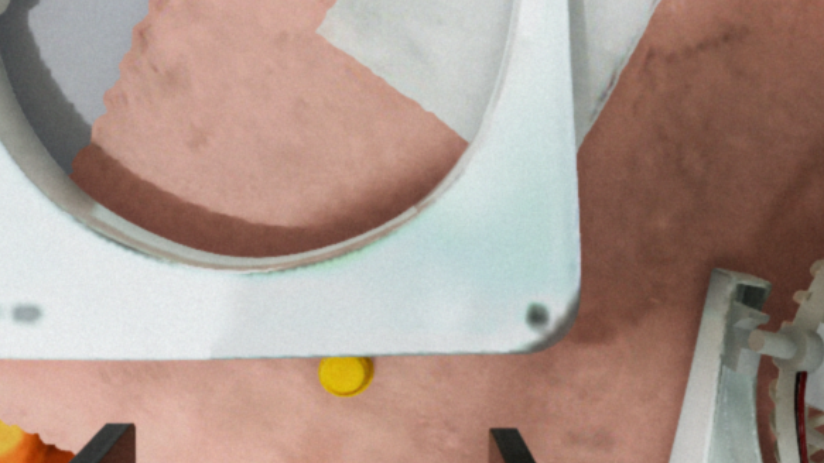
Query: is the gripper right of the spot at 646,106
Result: no
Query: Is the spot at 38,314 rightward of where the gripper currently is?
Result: no
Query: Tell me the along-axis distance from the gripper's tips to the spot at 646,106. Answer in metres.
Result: 0.041m
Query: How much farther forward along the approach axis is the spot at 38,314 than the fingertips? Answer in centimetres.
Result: 1.5cm
